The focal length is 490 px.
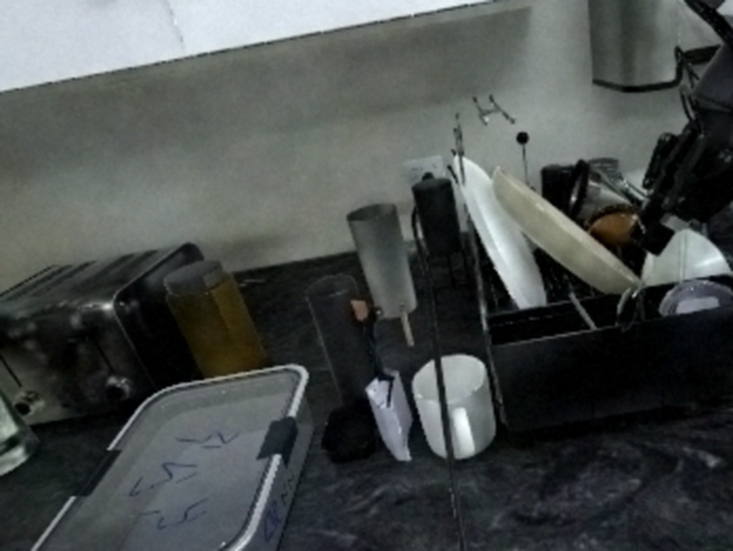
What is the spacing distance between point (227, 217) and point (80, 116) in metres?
0.265

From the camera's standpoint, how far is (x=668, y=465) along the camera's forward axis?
442 mm

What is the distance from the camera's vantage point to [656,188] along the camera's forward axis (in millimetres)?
391

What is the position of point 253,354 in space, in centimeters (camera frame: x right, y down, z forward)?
(-16.0, 12.4, 83.8)

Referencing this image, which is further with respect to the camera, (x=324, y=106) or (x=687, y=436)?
(x=324, y=106)

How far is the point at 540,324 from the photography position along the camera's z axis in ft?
1.545

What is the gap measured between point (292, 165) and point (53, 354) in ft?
1.443

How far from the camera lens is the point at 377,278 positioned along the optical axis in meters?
0.854

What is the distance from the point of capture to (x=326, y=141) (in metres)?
0.876

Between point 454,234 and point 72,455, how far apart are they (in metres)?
0.615

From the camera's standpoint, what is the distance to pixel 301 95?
0.851 m

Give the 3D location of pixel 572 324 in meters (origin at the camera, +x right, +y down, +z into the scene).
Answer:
(0.214, 0.051, 0.466)

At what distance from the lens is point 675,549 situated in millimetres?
373

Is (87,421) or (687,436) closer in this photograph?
(687,436)

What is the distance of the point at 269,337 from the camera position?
95.4 cm

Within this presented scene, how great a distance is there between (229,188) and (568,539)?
772mm
